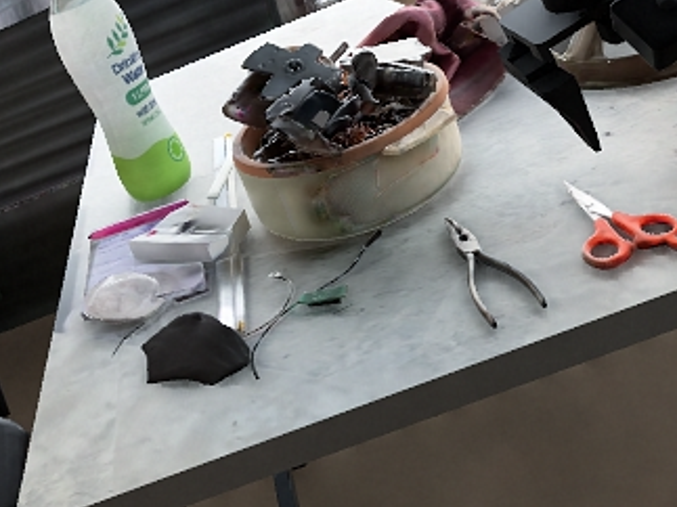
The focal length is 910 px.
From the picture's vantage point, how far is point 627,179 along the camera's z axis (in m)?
0.729

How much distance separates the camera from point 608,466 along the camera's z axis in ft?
4.912

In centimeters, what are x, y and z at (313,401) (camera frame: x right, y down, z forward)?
(-1.8, 10.0, 61.6)

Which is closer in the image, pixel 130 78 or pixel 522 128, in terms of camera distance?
pixel 522 128

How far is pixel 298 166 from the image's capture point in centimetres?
75.0

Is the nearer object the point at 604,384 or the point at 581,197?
the point at 581,197

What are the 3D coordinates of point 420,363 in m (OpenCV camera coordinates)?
(0.053, 0.074, 0.616)

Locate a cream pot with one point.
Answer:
[399,170]

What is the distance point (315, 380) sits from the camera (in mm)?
635

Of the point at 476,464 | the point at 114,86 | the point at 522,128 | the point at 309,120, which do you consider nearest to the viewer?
the point at 309,120

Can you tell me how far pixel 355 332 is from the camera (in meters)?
0.669

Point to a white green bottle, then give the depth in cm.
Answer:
(105, 86), 93.2 cm

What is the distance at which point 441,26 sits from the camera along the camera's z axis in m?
0.944

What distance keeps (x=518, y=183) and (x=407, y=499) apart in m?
0.917

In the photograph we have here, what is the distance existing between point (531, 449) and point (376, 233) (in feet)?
3.027

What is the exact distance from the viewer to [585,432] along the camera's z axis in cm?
157.2

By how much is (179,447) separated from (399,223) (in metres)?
0.281

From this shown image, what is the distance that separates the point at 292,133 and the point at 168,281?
0.182m

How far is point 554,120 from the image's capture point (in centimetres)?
85.2
